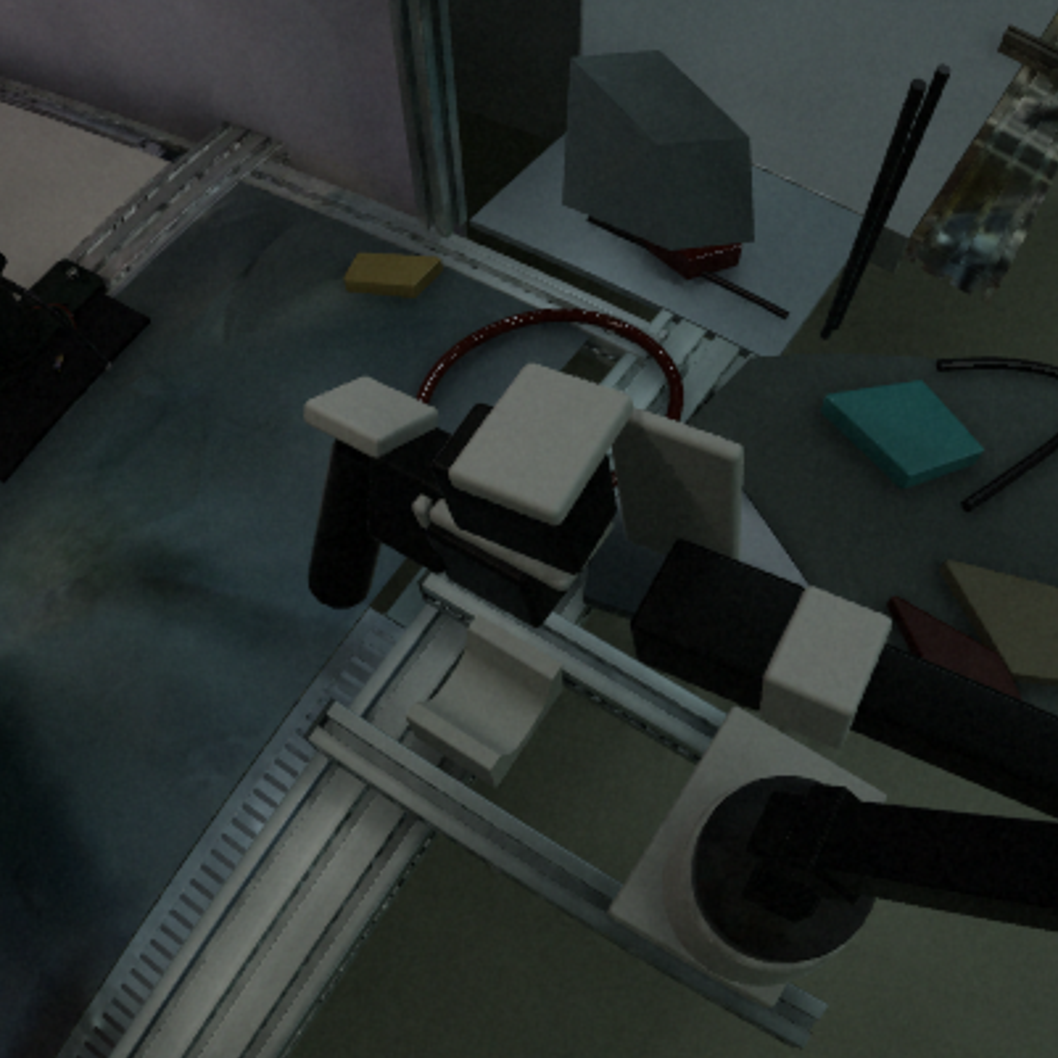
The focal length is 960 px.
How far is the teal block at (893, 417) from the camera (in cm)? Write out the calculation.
True size ≈ 8.9 cm
Edges: (862, 387), (949, 472)
Size in pixels = √((949 - 862)² + (472 - 387)²) = 122 px
Distance = focal length × true size / size in pixels = 960 × 8.9 / 122 = 70.0 cm
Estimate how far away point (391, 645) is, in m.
0.602
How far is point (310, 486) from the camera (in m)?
0.638
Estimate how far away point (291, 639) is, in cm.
59.8
